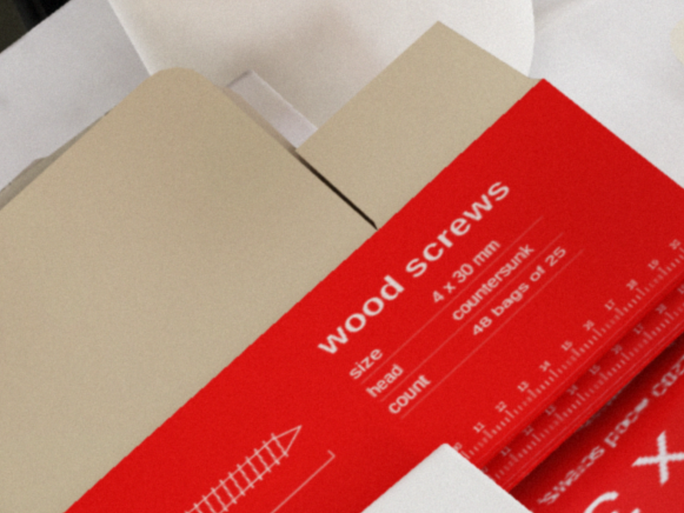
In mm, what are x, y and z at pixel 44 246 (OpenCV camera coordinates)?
(-102, -3, 1424)

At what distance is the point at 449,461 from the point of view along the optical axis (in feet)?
4.294

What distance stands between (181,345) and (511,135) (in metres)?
0.132

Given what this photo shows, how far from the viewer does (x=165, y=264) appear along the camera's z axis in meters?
1.413

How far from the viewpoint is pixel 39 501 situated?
4.520 ft

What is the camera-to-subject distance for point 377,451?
1359mm

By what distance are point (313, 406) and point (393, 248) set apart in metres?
0.063

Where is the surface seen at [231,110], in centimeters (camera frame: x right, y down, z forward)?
(-3.8, -5.0, 143.5)

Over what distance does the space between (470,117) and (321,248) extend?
0.225ft

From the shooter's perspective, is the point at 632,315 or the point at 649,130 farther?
the point at 649,130

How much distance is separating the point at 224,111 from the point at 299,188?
1.65 inches

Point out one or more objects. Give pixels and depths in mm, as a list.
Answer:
- flat carton (519, 462): 1349 mm

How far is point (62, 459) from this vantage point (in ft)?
4.539

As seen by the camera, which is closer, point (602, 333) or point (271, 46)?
point (602, 333)

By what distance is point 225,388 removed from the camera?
138.4 centimetres

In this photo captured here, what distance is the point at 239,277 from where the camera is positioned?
4.610 ft

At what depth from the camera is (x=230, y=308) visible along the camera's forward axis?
140.0 centimetres
